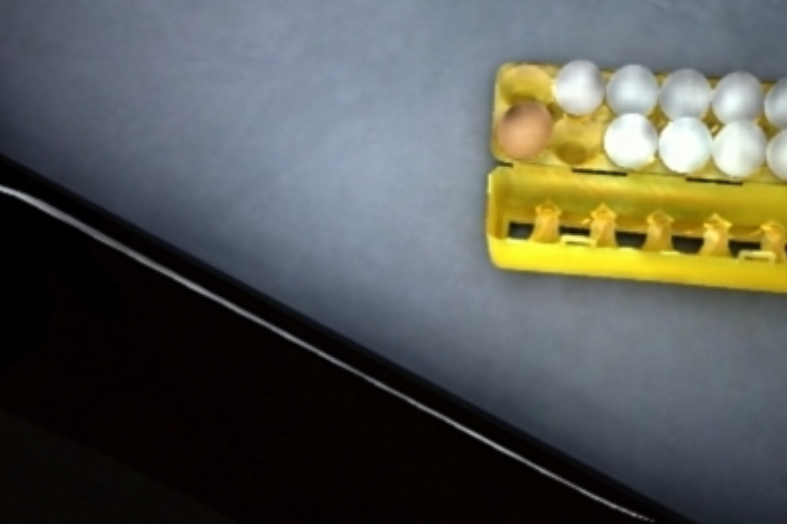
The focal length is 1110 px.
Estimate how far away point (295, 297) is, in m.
0.873
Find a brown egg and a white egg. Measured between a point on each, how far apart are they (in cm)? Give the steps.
Brown egg: pixel (532, 120), depth ≈ 86.5 cm
White egg: pixel (745, 153), depth ≈ 86.5 cm
Difference in the image plane ≈ 16.8 cm
Depth difference = 86.5 - 86.5 = 0.0 cm
Distance = √(difference in the image plane² + depth difference²) = √(16.8² + 0.0²) = 16.8 cm
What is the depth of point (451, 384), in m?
0.844
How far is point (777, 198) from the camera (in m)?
0.884
